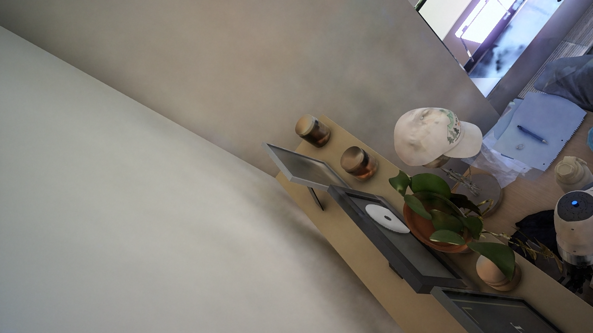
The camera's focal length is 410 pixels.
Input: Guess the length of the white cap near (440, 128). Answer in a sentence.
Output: The overall length of the white cap near (440, 128) works out to 25.5 centimetres.
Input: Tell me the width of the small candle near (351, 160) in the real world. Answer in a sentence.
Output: The small candle near (351, 160) is roughly 9.1 centimetres across.
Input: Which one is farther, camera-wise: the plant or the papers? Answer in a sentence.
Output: For the plant versus the papers, the deeper object is the papers.
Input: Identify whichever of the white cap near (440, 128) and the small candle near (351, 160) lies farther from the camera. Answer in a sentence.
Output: Between the white cap near (440, 128) and the small candle near (351, 160), the more distant from the lens is the white cap.
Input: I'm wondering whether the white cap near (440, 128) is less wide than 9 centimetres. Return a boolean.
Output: false
